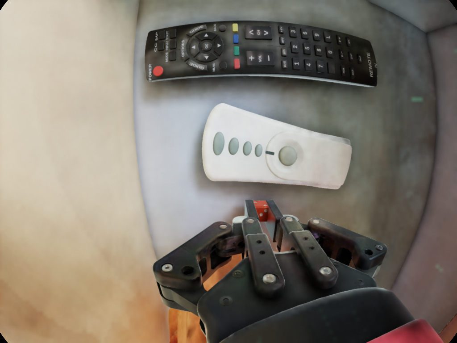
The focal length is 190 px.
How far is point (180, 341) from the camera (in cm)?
10.9
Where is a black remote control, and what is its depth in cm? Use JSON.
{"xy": [250, 43], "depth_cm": 12.7}
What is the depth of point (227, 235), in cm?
11.2
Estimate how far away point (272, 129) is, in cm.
13.5
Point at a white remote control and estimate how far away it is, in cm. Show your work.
Position in the image: (244, 148)
Edge pixels: (266, 182), (284, 122)
Apparent size = √((284 − 266)² + (182 − 122)²) = 63 px
Physical size ≈ 4.7 cm
Depth = focal length × physical size ÷ apparent size = 190 × 4.7 ÷ 63 = 14.2 cm
